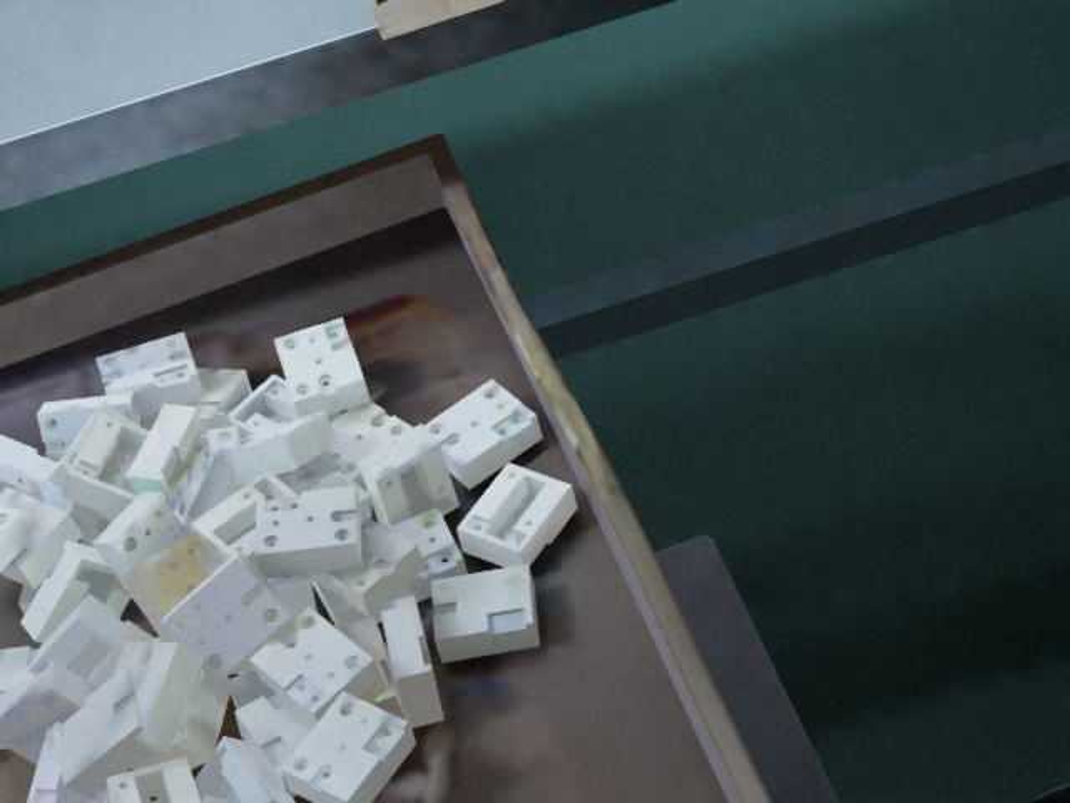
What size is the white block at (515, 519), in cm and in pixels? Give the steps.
Real size ≈ 3.8 cm
Edges: (484, 560), (550, 476)
Apparent size = sqrt((550 - 484)^2 + (560 - 476)^2) = 107 px
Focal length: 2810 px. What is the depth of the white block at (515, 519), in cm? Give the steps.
Depth = focal length * real size / apparent size = 2810 * 3.8 / 107 = 99.8 cm
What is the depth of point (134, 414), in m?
1.041
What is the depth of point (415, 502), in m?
1.017
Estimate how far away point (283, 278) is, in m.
1.120
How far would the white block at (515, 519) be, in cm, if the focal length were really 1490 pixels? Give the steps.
Depth = focal length * real size / apparent size = 1490 * 3.8 / 107 = 52.9 cm
